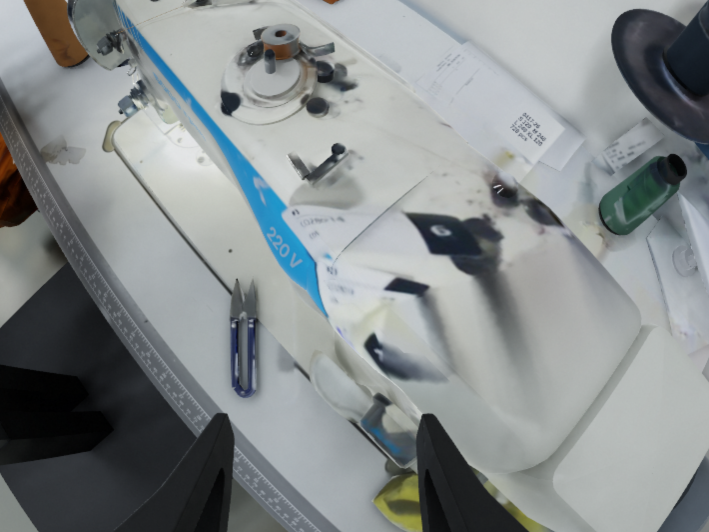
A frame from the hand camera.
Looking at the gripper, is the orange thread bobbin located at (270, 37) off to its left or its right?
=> Left.
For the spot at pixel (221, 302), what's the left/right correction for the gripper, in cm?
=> Left 10.0 centimeters.
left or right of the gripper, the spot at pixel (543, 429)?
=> Right.
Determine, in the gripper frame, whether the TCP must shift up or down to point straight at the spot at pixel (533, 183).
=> Down.
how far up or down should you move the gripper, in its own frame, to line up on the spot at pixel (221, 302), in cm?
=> Down 15.8 centimeters.
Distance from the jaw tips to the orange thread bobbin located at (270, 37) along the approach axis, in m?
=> 0.160 meters.
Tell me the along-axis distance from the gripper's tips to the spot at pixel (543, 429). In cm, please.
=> 2.5 centimeters.
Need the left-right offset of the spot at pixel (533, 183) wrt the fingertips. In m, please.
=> Right 0.219 meters.
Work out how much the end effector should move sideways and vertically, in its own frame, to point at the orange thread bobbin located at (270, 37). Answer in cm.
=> Left 2.9 centimeters and up 8.0 centimeters.
